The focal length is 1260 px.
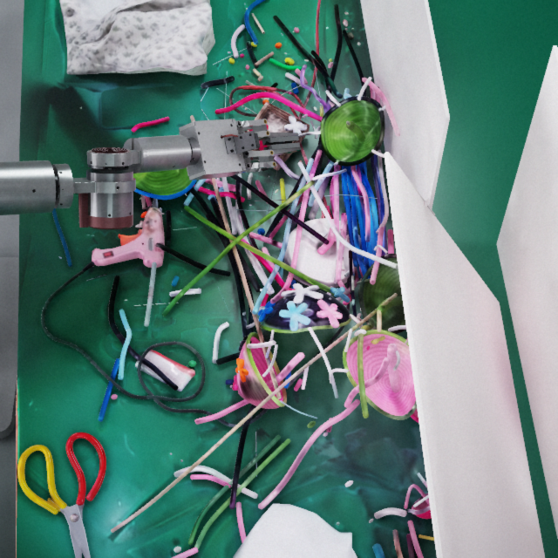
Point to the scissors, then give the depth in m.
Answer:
(75, 518), 1.696 m

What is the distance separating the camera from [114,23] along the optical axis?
6.880 feet

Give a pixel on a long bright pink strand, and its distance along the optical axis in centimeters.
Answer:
(314, 117), 200.9 centimeters

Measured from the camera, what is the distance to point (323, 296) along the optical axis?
1.80m

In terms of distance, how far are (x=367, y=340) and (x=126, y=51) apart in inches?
27.35

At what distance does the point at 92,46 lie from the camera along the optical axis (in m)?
2.11

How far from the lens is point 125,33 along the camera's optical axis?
2.09 metres

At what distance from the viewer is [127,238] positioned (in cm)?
192.4

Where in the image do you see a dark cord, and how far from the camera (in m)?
[117, 385], 1.801 m

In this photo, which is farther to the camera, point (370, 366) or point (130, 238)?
point (130, 238)

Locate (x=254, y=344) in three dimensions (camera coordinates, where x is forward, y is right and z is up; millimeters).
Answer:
(1743, -34, -91)

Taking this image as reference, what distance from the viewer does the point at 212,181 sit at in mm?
1993

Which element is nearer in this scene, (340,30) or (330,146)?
(330,146)

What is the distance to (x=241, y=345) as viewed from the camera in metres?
1.78

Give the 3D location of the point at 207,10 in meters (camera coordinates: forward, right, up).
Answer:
(2.110, -0.119, 0.450)

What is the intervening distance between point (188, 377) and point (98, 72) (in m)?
0.59

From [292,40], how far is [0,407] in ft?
3.23

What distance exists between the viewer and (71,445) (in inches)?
69.02

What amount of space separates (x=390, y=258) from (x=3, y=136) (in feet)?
4.79

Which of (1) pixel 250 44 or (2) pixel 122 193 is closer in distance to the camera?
(2) pixel 122 193

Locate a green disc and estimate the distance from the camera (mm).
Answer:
(343, 132), 2007 mm
